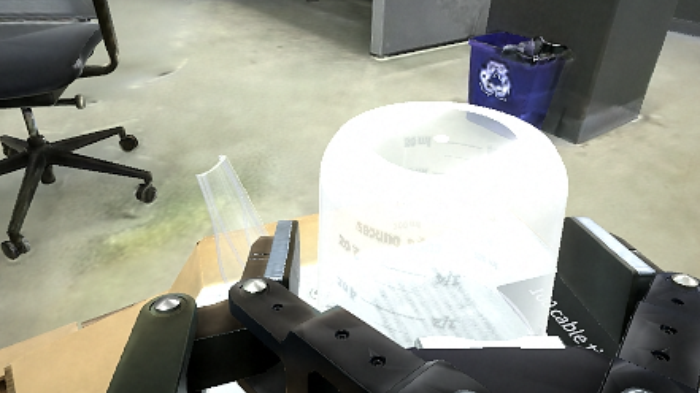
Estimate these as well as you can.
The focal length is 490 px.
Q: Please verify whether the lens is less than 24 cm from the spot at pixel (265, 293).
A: yes
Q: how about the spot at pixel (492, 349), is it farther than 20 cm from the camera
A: no
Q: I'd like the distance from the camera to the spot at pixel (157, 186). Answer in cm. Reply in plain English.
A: Maybe 172.5 cm.
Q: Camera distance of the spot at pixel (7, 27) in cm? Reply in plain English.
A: Looks like 143.8 cm.
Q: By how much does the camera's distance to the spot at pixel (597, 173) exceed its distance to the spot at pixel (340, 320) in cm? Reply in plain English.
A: The gap is 183.3 cm.
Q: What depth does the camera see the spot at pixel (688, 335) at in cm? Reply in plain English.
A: 9.3 cm from the camera.
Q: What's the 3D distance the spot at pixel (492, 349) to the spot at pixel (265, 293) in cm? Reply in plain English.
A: Best guess: 5.0 cm.
